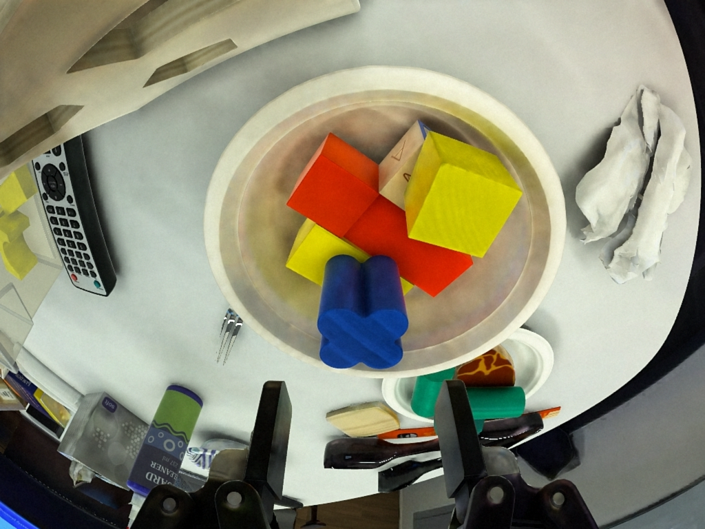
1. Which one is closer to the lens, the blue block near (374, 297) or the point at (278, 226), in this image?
blue block near (374, 297)
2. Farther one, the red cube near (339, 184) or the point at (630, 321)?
point at (630, 321)
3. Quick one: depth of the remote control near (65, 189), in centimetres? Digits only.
15.6
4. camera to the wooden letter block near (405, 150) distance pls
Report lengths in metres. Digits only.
0.130
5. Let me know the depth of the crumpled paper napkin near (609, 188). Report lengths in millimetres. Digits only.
135
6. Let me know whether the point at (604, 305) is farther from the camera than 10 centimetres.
yes
